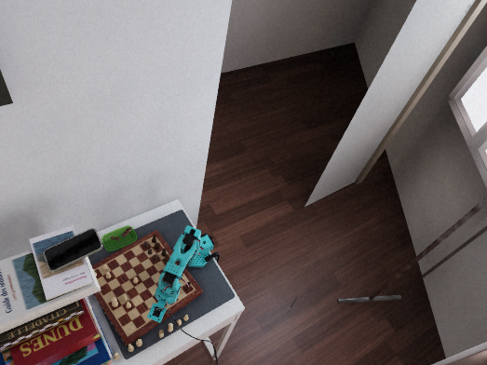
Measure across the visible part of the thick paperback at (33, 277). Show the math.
Actual span ≈ 17.2 cm
Edges: (23, 252), (47, 313)
Apparent span = √((47 - 23)² + (313 - 252)²) = 66 px
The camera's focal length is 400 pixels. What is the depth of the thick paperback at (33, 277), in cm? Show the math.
Distance = focal length · actual span / apparent span = 400 · 17.2 / 66 = 104.2 cm
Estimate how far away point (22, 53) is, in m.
0.81
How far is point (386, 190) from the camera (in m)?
2.89
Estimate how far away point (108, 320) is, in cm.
128.8
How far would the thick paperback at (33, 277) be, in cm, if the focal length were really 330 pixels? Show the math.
Distance = focal length · actual span / apparent span = 330 · 17.2 / 66 = 86.0 cm
